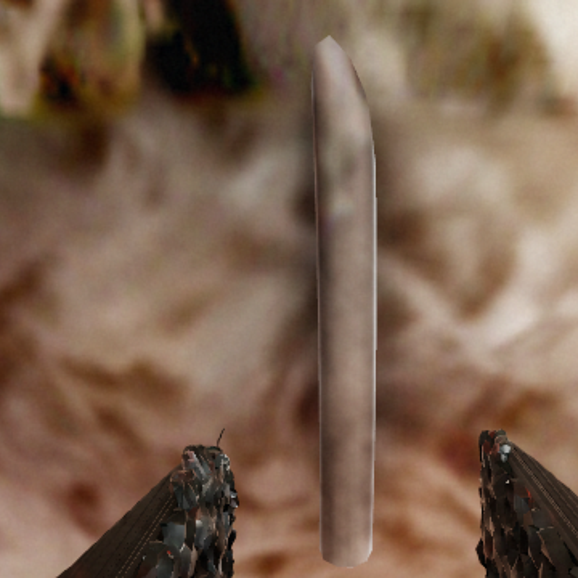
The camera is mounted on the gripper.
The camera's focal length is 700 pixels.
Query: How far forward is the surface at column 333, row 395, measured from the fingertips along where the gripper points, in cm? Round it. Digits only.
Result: 1
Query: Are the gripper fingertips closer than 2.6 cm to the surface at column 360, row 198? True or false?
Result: False
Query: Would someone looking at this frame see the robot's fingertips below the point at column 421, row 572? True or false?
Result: False
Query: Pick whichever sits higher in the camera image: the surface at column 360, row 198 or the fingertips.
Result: The surface at column 360, row 198
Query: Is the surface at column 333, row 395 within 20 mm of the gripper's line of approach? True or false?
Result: True
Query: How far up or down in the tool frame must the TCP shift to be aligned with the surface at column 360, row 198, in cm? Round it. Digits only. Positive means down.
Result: -4
